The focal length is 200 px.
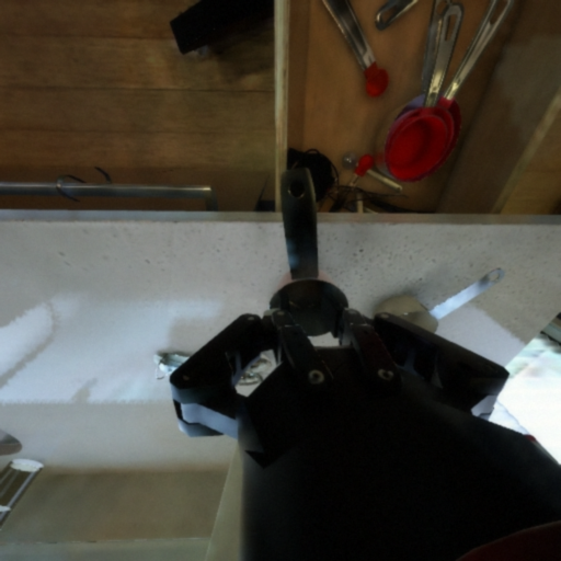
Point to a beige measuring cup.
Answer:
(409,311)

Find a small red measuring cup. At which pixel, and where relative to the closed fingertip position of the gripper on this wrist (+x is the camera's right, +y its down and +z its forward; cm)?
(426, 129), offset (15.9, -20.3, 7.3)

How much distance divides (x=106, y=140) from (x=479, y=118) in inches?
49.67

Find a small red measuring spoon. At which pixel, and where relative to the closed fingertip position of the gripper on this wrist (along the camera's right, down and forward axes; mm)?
[363,167], offset (93, -174, 102)

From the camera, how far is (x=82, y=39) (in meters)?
0.720

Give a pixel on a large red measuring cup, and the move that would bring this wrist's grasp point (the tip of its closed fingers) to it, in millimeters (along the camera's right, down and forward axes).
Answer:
(465,65), offset (158, -227, 22)

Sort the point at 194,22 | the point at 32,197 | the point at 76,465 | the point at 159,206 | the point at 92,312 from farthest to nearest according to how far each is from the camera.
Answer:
the point at 194,22, the point at 76,465, the point at 32,197, the point at 159,206, the point at 92,312

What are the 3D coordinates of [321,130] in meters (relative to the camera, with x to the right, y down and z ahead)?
(0.053, -0.194, 0.259)

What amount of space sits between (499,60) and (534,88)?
6.7 cm

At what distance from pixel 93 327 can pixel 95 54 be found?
112.8cm

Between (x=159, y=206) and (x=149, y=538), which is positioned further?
(x=149, y=538)

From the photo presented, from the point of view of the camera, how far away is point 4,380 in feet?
0.929

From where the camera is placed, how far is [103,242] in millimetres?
178

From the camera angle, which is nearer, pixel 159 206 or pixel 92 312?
pixel 92 312

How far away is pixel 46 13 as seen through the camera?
687 mm

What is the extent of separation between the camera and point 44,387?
0.964 ft

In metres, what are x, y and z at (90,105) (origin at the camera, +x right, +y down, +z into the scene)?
(-0.776, -0.714, 0.816)

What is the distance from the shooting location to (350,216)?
0.625 feet

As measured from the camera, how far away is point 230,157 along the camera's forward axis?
0.921m

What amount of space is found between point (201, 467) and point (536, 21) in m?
0.882

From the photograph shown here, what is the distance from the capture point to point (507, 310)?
0.231 m
